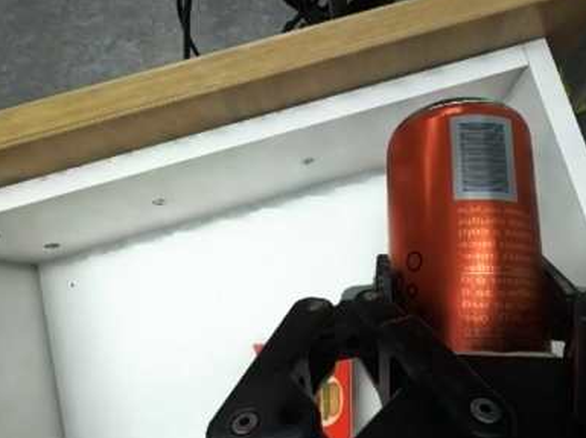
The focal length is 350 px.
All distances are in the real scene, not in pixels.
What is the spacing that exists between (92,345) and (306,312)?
0.824 feet

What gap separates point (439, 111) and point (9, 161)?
204 mm

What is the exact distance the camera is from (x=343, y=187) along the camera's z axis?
0.278m

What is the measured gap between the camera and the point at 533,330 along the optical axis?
0.100m

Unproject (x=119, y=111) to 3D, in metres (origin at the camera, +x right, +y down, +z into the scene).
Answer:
(-0.071, -0.045, 0.184)

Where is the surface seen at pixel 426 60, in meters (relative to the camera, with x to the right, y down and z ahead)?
(0.075, -0.080, 0.177)

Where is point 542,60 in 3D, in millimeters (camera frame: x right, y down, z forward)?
(139, -84, 171)

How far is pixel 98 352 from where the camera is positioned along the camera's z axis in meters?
0.294

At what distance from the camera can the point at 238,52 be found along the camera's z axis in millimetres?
178

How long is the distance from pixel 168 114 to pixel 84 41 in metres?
1.345

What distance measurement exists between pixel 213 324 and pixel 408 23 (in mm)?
236

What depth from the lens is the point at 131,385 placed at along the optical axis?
28.1cm

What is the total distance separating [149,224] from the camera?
11.37 inches

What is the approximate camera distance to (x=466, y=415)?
5.8cm

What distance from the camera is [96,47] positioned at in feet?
4.278

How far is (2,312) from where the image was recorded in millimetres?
282
